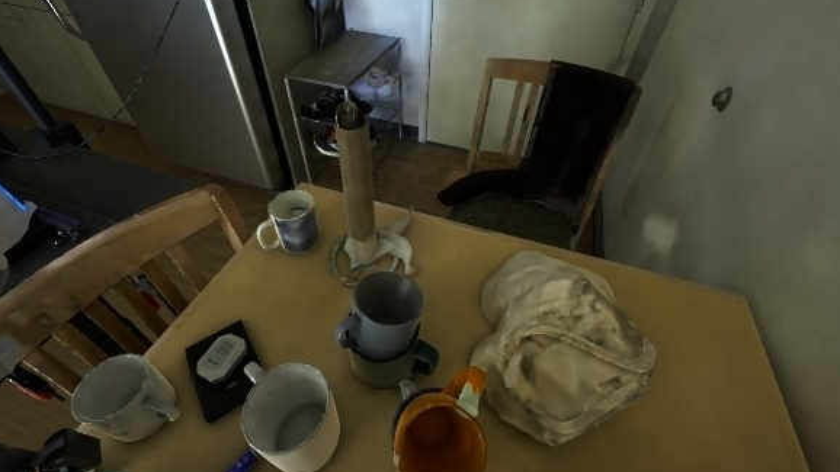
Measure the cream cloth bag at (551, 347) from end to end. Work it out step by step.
Actual span: about 25.6 cm
Edges: (494, 274), (607, 419)
Span in the image = sqrt((607 - 494)^2 + (419 - 274)^2) = 184 px
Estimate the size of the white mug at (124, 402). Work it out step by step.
Actual span: about 10.6 cm
Edges: (92, 370), (153, 431)
Span in the image = sqrt((153 - 92)^2 + (431 - 370)^2) = 86 px
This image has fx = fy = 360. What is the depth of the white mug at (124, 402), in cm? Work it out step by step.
Depth = focal length * actual span / span in the image = 360 * 10.6 / 86 = 44.4 cm
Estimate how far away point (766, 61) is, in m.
0.789
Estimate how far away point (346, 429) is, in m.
0.469
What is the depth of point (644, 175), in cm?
133.6
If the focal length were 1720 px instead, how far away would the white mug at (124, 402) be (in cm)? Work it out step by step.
Depth = focal length * actual span / span in the image = 1720 * 10.6 / 86 = 212.0 cm
